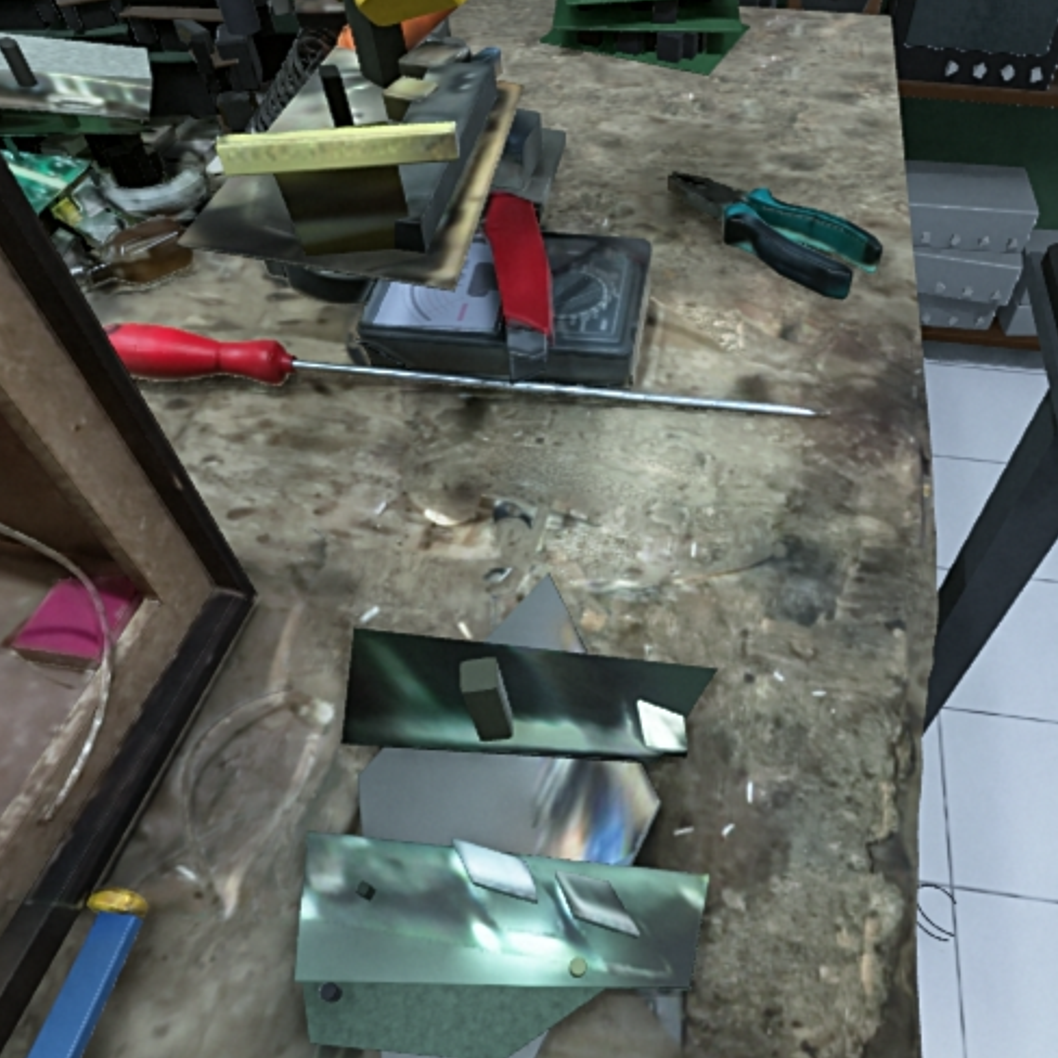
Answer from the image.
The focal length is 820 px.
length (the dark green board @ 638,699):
14.3 cm.
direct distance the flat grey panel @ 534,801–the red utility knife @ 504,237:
32.4 cm.
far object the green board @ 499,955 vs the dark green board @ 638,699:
The dark green board.
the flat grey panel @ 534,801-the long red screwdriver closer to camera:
The flat grey panel.
